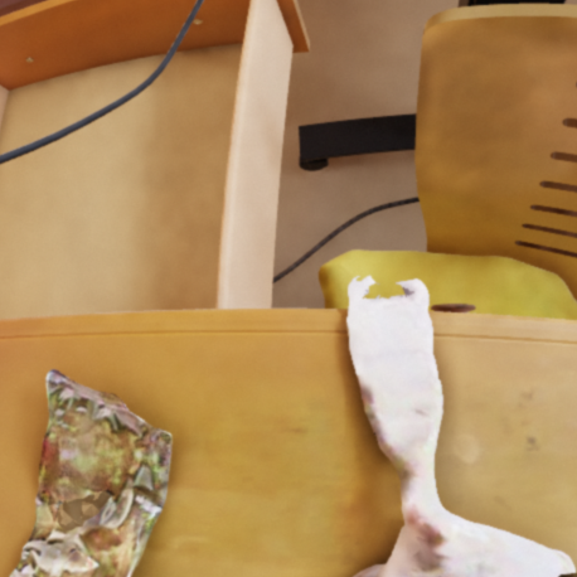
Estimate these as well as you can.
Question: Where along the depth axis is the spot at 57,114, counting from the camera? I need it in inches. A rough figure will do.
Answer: I'd say 21 inches.

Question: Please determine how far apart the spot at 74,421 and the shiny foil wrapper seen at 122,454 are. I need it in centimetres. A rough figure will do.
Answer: About 3 centimetres apart.

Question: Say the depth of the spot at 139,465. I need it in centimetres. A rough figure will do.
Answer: Its depth is about 29 centimetres.

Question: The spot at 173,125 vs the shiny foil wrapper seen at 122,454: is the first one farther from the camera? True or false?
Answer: true

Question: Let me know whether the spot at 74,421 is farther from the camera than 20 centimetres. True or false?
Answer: true

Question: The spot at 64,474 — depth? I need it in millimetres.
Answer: It's 299 millimetres away.

